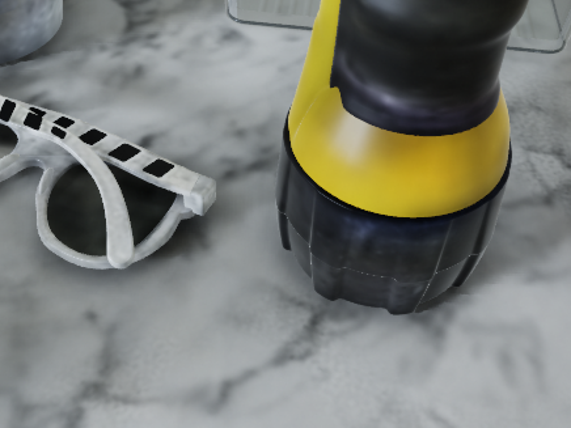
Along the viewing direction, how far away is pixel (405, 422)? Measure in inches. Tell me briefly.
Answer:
It's roughly 7.4 inches from the lens.
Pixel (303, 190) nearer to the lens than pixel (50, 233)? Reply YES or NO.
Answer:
YES
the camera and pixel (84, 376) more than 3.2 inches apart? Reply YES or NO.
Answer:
YES
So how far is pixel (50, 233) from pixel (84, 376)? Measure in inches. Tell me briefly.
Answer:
Somewhere around 1.9 inches.
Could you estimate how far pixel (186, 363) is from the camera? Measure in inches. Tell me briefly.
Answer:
Roughly 7.8 inches.
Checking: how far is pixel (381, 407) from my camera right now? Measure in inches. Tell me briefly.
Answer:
The depth is 7.5 inches.
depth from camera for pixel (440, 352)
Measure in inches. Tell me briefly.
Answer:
That's 8.0 inches.
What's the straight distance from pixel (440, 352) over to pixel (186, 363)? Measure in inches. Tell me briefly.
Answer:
I'd say 2.8 inches.
